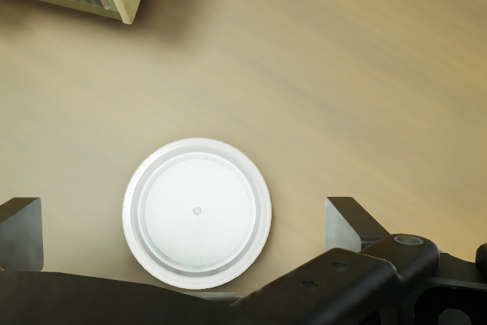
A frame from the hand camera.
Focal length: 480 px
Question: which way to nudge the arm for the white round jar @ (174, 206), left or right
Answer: left

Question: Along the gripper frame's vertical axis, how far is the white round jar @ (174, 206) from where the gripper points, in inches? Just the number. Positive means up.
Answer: -0.6

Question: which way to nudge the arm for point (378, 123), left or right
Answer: right

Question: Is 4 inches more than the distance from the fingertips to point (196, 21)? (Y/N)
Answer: N.

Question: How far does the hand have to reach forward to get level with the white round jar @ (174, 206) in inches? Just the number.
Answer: 2.9

